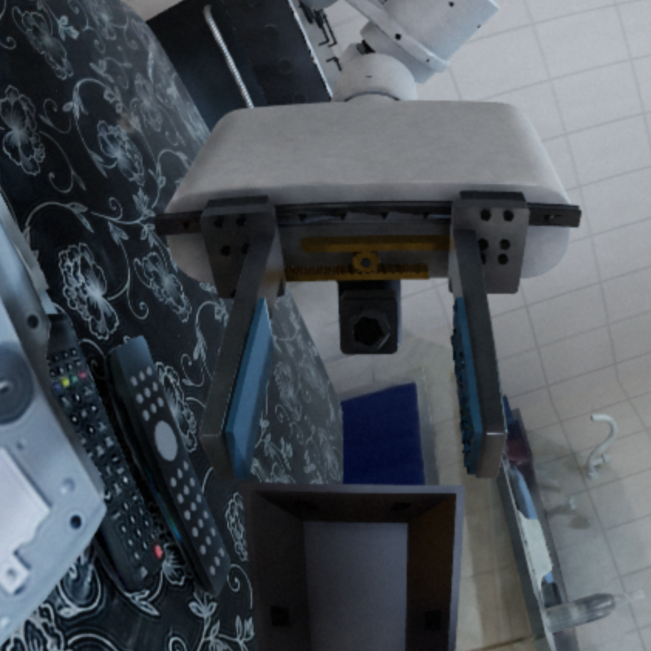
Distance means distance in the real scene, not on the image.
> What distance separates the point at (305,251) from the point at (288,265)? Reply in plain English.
The actual distance between the point at (305,251) and the point at (288,265) is close to 1.5 cm.
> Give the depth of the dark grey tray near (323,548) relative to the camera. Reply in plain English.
The distance between the lens and the dark grey tray near (323,548) is 11.0 cm.
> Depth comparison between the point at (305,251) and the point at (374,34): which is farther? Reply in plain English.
In terms of distance to the camera, between the point at (305,251) and the point at (374,34) the larger belongs to the point at (374,34).
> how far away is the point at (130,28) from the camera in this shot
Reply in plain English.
The point at (130,28) sits 58.0 cm from the camera.
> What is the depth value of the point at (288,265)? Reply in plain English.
Looking through the camera, the point at (288,265) is about 23.1 cm away.
